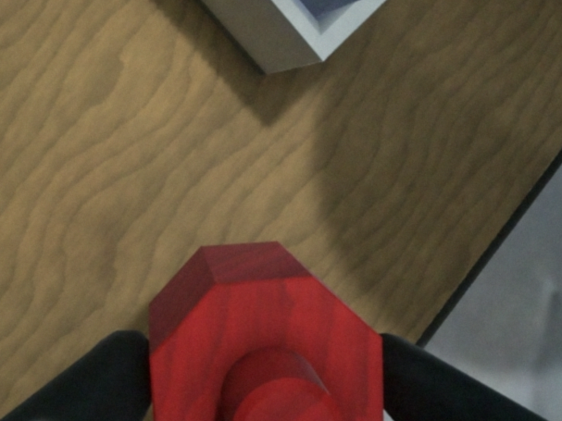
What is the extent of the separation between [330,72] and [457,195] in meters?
0.050

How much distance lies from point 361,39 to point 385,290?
0.222ft

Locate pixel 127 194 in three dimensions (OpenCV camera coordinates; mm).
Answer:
(-38, -4, 188)

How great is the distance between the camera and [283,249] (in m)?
0.109

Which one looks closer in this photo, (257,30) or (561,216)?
(257,30)

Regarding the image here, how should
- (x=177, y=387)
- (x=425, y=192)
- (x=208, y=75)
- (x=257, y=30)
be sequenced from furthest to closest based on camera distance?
(x=425, y=192)
(x=208, y=75)
(x=257, y=30)
(x=177, y=387)

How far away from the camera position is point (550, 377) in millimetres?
229

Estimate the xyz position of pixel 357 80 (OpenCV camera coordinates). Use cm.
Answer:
(2.0, -3.4, 20.2)

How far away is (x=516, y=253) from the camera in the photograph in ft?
0.727

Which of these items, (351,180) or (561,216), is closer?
(351,180)

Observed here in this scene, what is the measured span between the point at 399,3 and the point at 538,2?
0.136ft

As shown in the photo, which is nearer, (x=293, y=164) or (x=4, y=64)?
(x=4, y=64)

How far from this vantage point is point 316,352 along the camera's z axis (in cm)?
9.2

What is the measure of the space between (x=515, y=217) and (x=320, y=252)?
6.0 centimetres

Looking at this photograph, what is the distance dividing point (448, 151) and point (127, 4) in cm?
9.3

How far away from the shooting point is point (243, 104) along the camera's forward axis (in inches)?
7.63

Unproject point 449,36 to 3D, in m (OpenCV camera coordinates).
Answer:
(0.045, -0.047, 0.208)

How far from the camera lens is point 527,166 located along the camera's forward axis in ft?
0.718

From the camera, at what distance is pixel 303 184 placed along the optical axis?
20.1cm

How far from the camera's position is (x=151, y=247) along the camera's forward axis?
191mm

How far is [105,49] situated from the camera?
18.3cm

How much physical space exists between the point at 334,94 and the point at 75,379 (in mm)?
127

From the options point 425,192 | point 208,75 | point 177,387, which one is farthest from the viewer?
point 425,192
